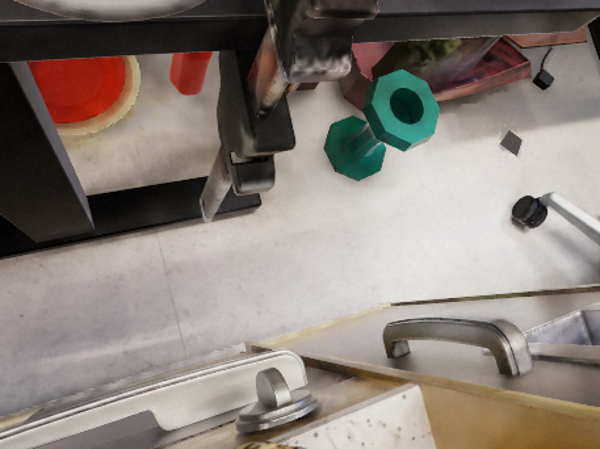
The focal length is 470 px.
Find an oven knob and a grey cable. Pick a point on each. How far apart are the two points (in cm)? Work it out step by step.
Oven knob: at (273, 387), depth ≈ 29.6 cm
Grey cable: at (150, 9), depth ≈ 10.3 cm
Gap in the image plane ≈ 14.9 cm
Depth gap = 29.6 - 10.3 = 19.3 cm
Distance = sqrt(gap in the image plane^2 + depth gap^2) = sqrt(14.9^2 + 19.3^2) = 24.4 cm
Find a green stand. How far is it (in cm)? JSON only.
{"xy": [412, 109], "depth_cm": 81.6}
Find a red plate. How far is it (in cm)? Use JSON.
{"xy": [114, 110], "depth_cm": 75.4}
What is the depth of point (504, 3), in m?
0.189
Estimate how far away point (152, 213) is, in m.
0.759
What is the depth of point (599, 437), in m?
0.180
